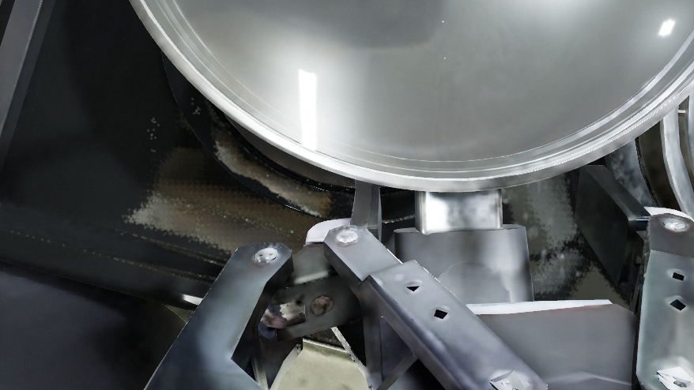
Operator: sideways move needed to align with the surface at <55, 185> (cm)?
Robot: 17.6 cm left
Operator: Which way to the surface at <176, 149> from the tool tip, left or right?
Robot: left
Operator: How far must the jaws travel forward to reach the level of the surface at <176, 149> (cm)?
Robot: 6.3 cm
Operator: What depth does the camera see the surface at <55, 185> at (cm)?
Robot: 22.6 cm
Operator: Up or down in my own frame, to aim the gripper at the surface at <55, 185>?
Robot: down
